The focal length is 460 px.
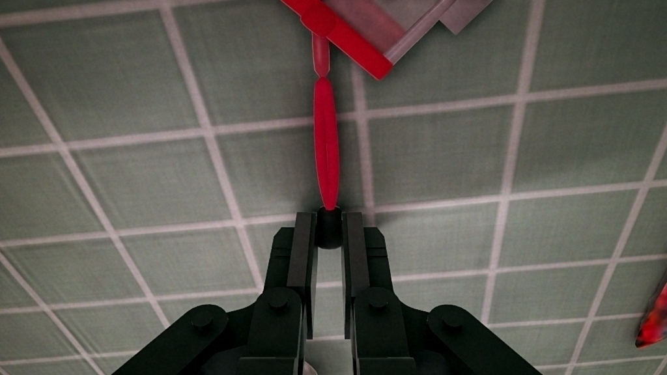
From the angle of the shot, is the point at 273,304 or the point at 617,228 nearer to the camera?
the point at 273,304

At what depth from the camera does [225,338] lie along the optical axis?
113 millimetres

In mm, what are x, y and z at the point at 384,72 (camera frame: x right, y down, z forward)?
(14, -31, 122)

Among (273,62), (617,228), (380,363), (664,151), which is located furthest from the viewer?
(617,228)

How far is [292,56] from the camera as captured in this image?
0.414 ft

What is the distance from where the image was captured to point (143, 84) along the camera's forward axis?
0.131m

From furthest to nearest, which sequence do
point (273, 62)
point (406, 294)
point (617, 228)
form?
1. point (406, 294)
2. point (617, 228)
3. point (273, 62)

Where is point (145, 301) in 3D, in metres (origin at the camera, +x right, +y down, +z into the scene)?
(-0.080, 0.048, 0.194)

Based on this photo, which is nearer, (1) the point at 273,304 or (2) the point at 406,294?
(1) the point at 273,304

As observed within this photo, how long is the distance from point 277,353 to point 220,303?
0.322 ft

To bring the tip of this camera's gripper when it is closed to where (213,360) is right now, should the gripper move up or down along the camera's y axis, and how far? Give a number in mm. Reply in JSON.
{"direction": "down", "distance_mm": 23}

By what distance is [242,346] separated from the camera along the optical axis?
0.113m

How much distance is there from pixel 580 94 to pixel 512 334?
0.125m

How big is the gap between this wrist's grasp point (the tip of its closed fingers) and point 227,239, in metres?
0.041

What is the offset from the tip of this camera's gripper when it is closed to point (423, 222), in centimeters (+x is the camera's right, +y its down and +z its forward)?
(3.4, -0.7, 1.1)

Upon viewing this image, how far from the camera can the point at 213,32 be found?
0.399 ft

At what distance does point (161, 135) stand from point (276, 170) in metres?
0.037

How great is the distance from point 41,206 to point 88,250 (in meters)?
0.024

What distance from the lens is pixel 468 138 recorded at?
0.472 ft

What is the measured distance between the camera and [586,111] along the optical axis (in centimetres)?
13.8

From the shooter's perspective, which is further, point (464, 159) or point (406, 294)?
point (406, 294)

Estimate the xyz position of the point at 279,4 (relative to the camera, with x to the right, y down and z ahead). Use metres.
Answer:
(-0.014, -0.047, 0.117)

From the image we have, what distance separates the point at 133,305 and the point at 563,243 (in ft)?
0.581

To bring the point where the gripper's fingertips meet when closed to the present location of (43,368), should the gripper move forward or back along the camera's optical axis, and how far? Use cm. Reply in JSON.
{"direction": "forward", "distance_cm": 7.2}

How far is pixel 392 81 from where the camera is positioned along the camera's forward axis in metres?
0.131

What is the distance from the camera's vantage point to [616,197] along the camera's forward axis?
0.160 metres
